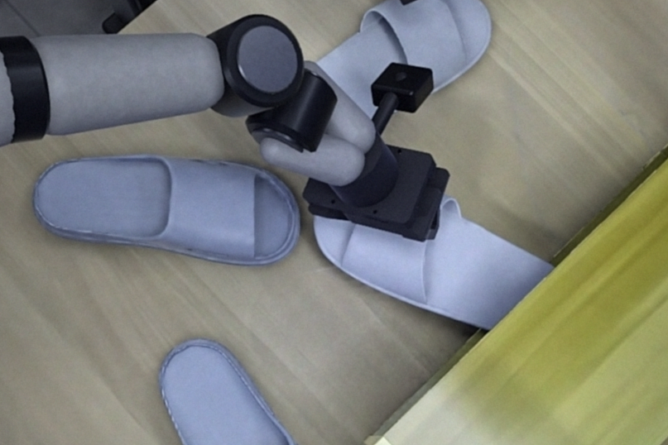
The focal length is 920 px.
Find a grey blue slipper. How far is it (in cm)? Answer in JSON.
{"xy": [127, 197], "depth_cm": 95.0}
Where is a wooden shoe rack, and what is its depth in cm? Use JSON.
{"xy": [476, 425], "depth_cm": 70.2}
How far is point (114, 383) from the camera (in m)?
0.933
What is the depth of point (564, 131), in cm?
98.9
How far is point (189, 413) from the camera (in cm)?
91.2
